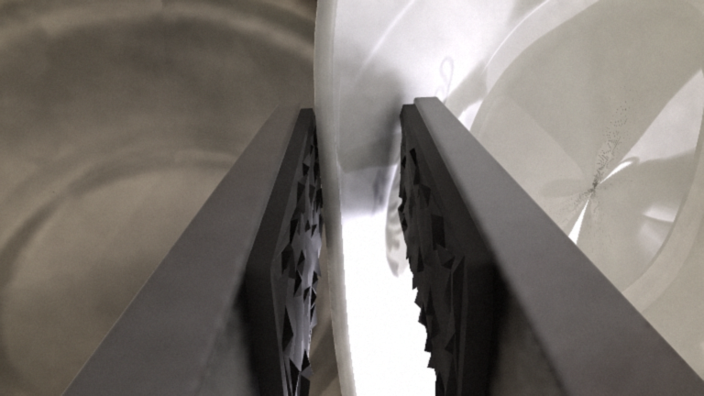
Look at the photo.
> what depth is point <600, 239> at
149 millimetres.
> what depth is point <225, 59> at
138 millimetres.
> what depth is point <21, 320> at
139 millimetres.
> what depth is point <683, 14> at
129 millimetres.
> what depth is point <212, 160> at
146 millimetres.
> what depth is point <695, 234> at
167 millimetres.
